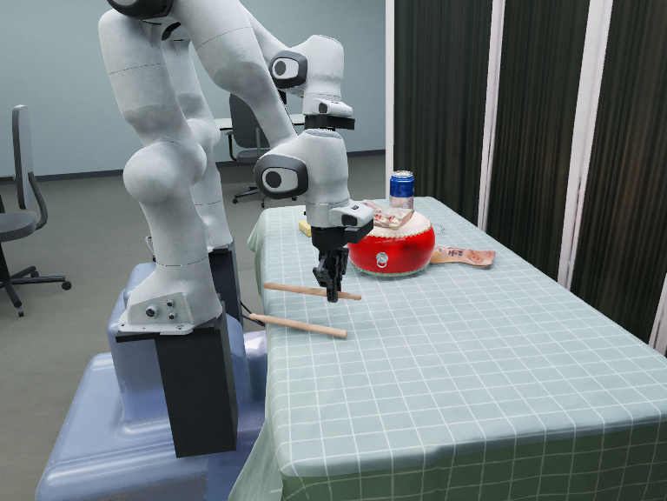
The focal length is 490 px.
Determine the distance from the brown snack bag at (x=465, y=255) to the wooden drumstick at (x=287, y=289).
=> 1.8 feet.
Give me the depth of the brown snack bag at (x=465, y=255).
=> 4.5 feet.
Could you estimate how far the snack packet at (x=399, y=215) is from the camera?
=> 4.1 feet.
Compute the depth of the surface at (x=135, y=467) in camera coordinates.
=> 3.8 feet.
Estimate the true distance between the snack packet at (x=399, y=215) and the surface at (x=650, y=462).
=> 2.3 feet.
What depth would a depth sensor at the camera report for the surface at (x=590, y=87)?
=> 5.1 feet.
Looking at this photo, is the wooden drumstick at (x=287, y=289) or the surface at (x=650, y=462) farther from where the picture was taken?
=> The wooden drumstick at (x=287, y=289).
